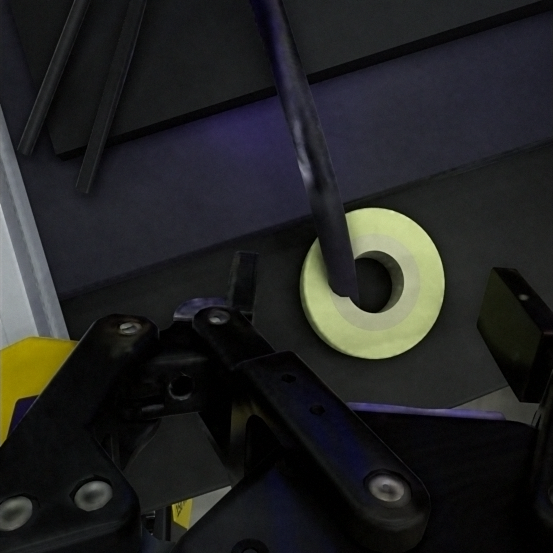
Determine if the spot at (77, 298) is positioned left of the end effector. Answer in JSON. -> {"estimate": true}
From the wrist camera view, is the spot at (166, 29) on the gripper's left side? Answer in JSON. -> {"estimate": true}
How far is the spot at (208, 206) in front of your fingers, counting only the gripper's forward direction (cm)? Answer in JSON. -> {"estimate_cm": 2.0}
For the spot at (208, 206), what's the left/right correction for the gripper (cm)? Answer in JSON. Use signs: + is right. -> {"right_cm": -5.1}
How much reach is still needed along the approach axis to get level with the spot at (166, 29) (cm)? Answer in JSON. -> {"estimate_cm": 4.5}
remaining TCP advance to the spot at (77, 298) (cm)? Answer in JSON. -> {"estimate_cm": 1.1}
